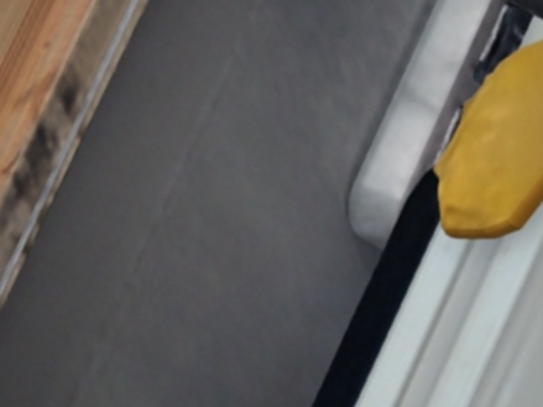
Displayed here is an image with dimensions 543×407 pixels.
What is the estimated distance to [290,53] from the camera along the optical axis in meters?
0.484

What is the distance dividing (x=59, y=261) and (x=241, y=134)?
5.5cm

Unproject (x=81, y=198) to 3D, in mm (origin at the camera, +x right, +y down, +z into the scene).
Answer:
(-41, -1, 453)

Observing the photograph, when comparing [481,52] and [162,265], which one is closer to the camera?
[162,265]

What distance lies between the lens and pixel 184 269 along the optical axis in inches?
18.89

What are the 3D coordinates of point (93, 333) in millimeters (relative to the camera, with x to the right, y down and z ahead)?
(-39, 29, 466)

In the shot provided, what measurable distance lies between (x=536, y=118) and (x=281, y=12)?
0.527 feet

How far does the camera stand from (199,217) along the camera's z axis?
0.479m

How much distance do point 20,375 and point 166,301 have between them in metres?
0.041

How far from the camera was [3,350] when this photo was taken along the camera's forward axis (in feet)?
1.476

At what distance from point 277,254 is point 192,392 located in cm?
3.9

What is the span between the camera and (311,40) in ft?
1.599

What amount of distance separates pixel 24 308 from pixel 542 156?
16.2 centimetres

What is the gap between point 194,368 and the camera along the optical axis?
491 millimetres

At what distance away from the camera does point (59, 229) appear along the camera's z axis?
1.481 ft

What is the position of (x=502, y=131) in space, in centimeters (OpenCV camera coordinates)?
(3.6, -1.1, 32.8)

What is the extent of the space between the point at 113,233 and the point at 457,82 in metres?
0.100

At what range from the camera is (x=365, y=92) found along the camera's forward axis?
1.656 feet

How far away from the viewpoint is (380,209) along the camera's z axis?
0.508 metres
